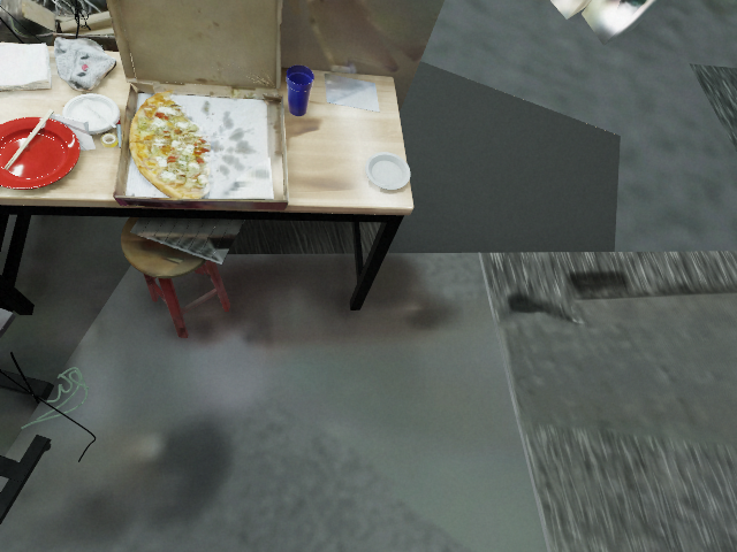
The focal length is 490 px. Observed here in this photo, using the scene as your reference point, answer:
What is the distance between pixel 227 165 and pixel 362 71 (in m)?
0.654

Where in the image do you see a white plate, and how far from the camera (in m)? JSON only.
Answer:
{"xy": [387, 175], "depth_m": 1.622}

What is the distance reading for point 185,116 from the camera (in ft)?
5.089

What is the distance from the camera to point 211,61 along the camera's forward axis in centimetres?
156.2

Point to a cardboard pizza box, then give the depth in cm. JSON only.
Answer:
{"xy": [182, 31], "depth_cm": 147.7}

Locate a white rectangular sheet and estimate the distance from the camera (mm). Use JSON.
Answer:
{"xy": [348, 92], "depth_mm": 1752}

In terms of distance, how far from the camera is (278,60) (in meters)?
1.572

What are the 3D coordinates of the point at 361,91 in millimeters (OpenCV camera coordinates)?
(-27, -672, 1767)

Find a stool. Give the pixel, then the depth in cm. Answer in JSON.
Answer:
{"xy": [160, 263], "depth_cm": 167.1}

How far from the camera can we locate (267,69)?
5.295 ft

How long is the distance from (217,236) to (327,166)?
47.2cm

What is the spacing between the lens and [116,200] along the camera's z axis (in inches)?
53.86

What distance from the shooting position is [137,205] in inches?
55.02

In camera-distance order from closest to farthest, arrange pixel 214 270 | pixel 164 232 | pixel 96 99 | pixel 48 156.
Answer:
1. pixel 48 156
2. pixel 96 99
3. pixel 164 232
4. pixel 214 270

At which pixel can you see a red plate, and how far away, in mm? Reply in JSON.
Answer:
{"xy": [33, 161], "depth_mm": 1396}

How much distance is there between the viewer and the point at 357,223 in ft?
7.730

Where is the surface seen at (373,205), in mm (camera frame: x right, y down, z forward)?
(17, -228, 1561)

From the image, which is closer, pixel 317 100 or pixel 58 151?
pixel 58 151

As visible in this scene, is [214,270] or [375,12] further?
[214,270]

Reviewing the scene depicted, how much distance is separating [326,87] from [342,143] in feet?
0.821

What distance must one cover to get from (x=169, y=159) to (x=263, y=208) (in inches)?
12.58

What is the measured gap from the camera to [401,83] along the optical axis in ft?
6.159
